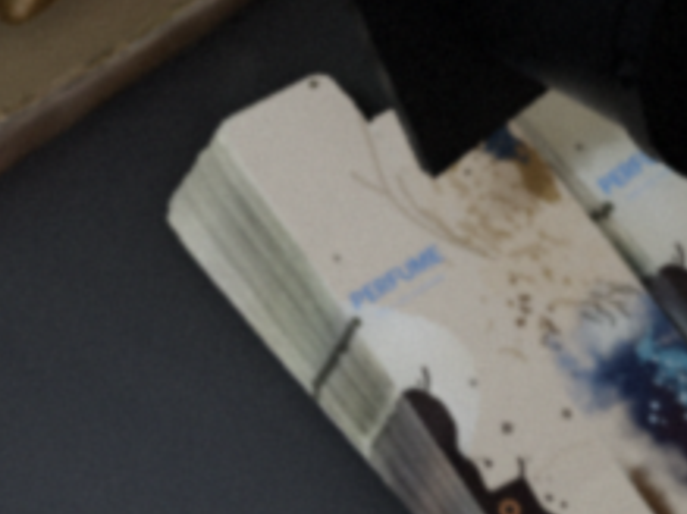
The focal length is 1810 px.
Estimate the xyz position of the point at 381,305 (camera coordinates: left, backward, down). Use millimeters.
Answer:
(-10, -474, 13)

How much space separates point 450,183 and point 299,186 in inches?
1.60

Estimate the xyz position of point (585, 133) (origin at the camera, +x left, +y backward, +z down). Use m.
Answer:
(-0.066, -0.499, -0.034)

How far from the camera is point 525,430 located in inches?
18.18

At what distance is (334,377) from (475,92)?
0.098 metres

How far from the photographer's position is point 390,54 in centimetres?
40.4

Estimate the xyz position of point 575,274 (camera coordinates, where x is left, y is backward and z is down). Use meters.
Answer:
(-0.061, -0.479, 0.004)

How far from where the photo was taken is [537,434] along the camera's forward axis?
462mm

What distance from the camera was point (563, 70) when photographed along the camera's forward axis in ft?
1.260

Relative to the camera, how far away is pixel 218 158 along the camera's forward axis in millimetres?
497

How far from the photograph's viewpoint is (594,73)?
37.3cm

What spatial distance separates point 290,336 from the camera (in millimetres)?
490

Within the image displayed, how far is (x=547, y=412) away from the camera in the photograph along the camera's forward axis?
18.26 inches

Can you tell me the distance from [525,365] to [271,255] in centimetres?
7.4

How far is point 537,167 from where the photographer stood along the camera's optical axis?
491mm
